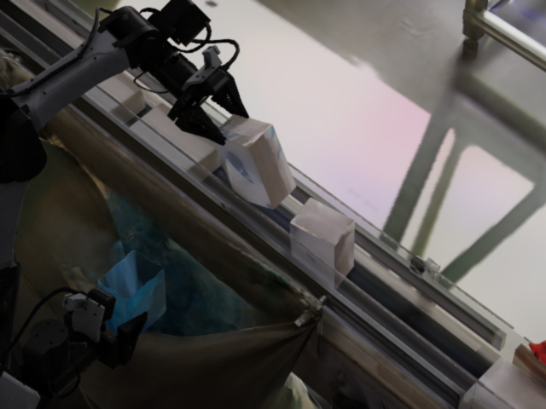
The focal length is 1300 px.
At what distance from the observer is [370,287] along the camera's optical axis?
6.990ft

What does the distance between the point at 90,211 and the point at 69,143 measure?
0.496 feet

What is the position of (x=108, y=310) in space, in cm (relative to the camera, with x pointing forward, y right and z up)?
(197.8, -25.1, -16.2)

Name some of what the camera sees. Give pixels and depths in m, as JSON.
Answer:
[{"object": "metal rack", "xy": [474, 11], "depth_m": 3.357}]

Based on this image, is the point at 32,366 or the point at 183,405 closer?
the point at 32,366

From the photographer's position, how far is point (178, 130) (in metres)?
2.264

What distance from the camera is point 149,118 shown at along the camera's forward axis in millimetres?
2282

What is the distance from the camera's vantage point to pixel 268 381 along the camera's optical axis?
2128 millimetres

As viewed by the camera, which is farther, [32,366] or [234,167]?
[234,167]

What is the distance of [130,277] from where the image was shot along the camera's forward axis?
6.949ft

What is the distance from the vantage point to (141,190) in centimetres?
221.0

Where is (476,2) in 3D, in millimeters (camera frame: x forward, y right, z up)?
(3333, 522, 520)

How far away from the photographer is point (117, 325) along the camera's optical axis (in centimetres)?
207.1

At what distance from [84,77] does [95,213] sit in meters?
0.391

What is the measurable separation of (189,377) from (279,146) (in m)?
0.409

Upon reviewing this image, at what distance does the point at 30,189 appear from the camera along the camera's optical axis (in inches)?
90.36

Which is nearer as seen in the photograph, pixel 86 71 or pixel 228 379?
pixel 86 71

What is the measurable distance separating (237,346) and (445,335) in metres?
0.333
